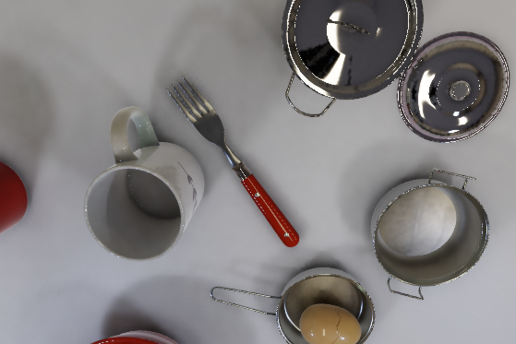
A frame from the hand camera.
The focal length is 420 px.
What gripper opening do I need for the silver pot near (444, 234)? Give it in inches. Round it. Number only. 4
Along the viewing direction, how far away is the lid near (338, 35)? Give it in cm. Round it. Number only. 30
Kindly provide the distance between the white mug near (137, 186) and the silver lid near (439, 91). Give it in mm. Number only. 292
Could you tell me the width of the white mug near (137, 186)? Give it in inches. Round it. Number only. 3
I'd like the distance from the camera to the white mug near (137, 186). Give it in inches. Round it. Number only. 16
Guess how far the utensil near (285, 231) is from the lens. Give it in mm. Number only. 410
